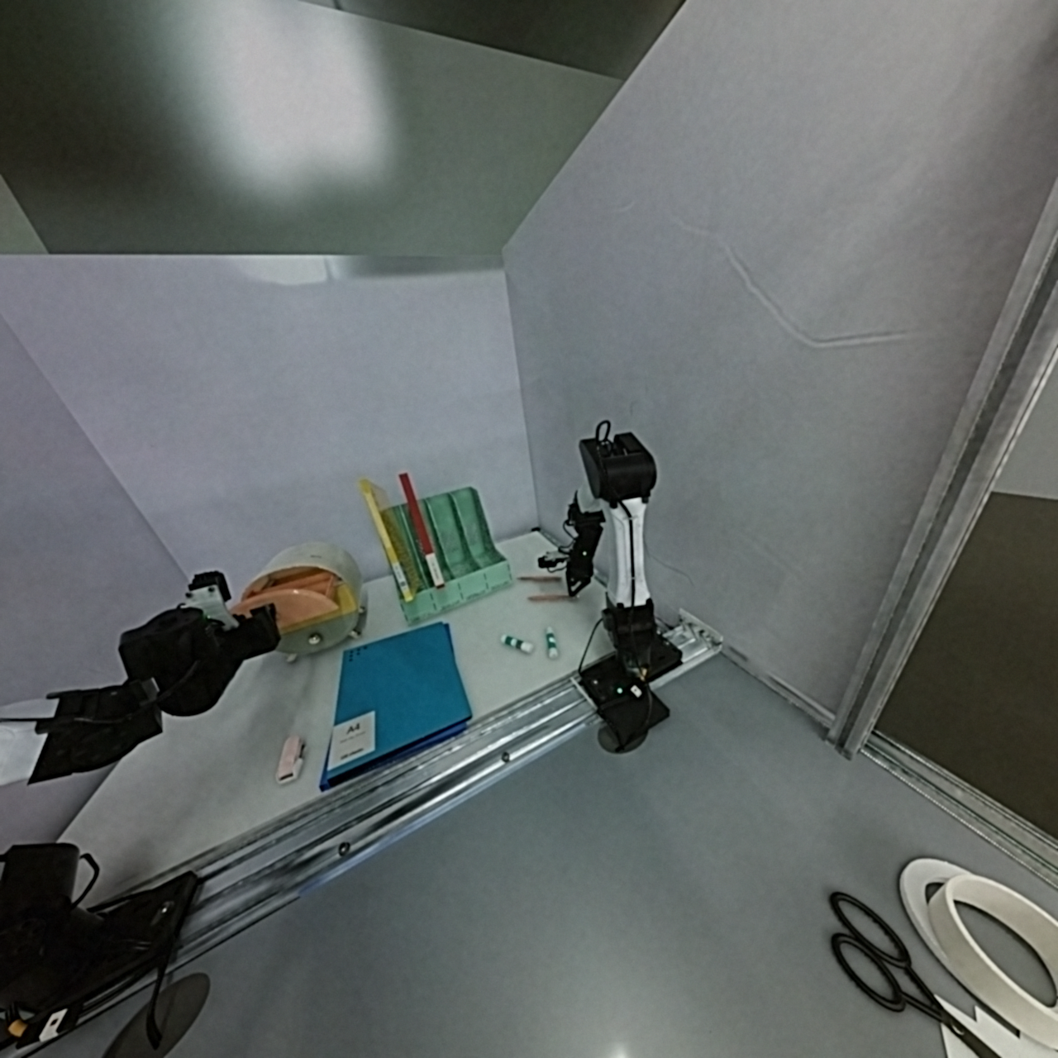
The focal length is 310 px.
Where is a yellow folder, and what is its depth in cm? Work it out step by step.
Location: (398, 561)
Edge pixels: (370, 481), (414, 595)
Size in pixels = sqrt((414 - 370)**2 + (595 - 481)**2) = 122 px
Actual size ~ 31.6 cm
Distance = focal length * actual size / size in pixels = 310 * 31.6 / 122 = 80.3 cm
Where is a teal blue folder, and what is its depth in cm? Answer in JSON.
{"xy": [412, 680], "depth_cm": 65.0}
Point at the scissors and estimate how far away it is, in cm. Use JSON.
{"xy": [906, 964], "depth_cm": 28.6}
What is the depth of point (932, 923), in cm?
29.6
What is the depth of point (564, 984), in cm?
30.5
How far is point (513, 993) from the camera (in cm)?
30.4
